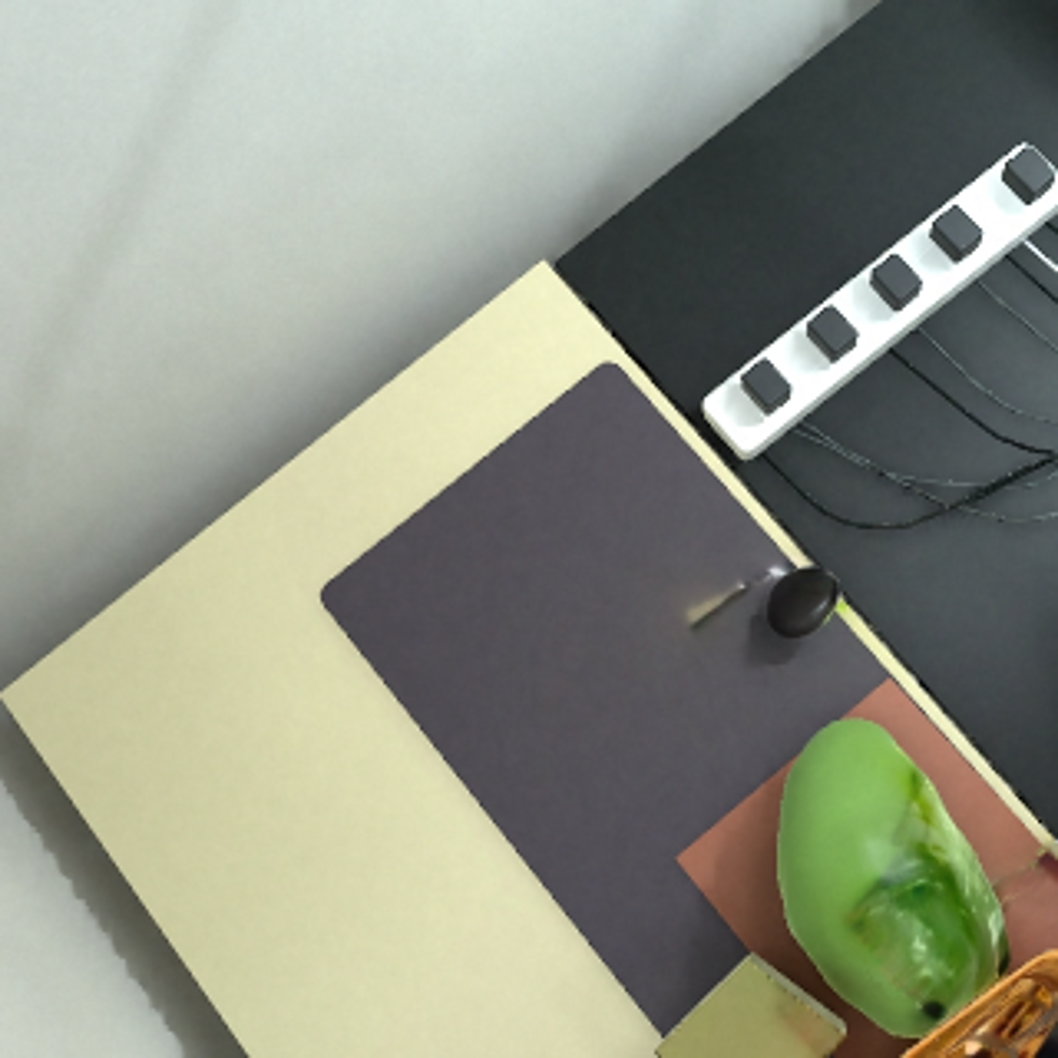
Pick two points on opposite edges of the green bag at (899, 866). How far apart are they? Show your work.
Physical size: about 13.6 cm
Opposite edges: (793, 932), (958, 830)
Size in the image = sqrt((958 - 793)^2 + (932 - 830)^2) = 194 px
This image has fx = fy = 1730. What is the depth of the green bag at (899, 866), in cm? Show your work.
Depth = focal length * physical size / size in the image = 1730 * 13.6 / 194 = 121.3 cm
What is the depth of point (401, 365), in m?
1.539
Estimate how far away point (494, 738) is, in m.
1.313
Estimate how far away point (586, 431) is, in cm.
135.5
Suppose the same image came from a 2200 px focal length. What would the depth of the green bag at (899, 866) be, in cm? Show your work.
Depth = focal length * physical size / size in the image = 2200 * 13.6 / 194 = 154.2 cm
